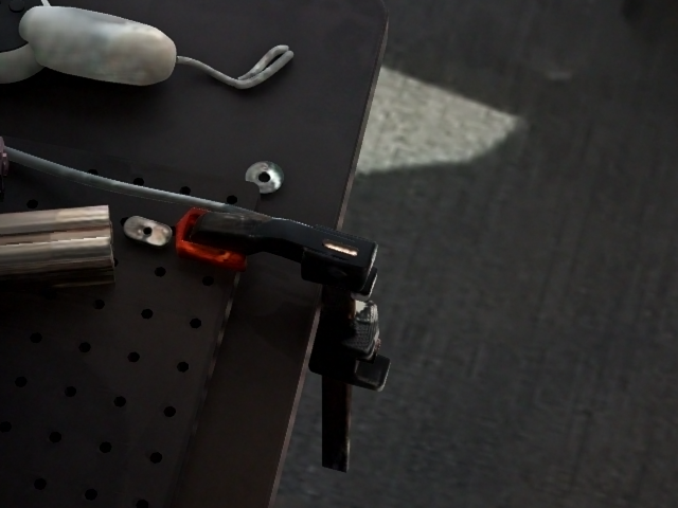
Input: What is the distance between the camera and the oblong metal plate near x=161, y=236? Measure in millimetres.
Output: 943mm
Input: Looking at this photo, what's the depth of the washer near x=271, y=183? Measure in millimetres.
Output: 978mm
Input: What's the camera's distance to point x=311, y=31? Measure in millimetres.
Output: 1035mm
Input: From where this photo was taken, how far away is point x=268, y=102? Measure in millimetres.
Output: 1009mm
